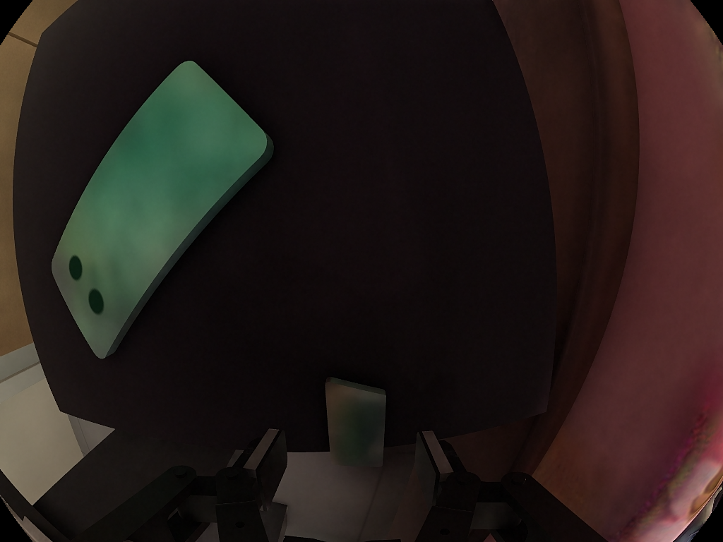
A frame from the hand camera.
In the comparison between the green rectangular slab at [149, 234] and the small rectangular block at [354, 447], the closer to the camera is the green rectangular slab.
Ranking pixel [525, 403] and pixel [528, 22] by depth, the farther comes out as pixel [528, 22].
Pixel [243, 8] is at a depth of 4.5 inches.
